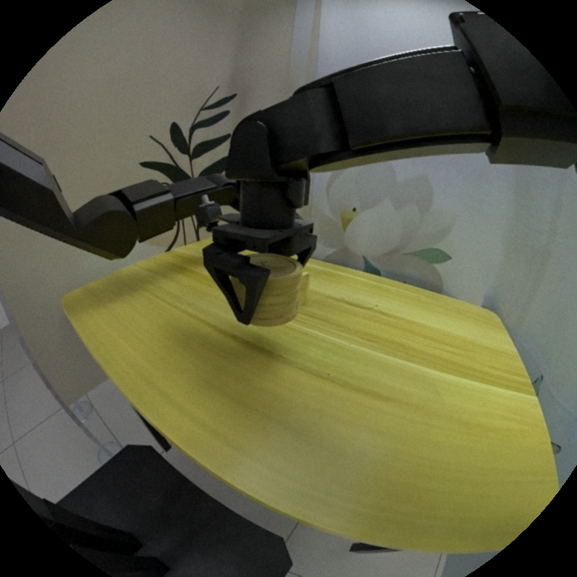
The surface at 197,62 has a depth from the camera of 45.3 centimeters.
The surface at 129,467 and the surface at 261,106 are 117.3 centimeters apart.
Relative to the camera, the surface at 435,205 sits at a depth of 47.1 centimeters.
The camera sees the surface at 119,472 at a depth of 40.8 centimeters.
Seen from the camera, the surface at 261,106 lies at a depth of 55.5 centimeters.
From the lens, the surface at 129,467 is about 43.8 centimeters away.
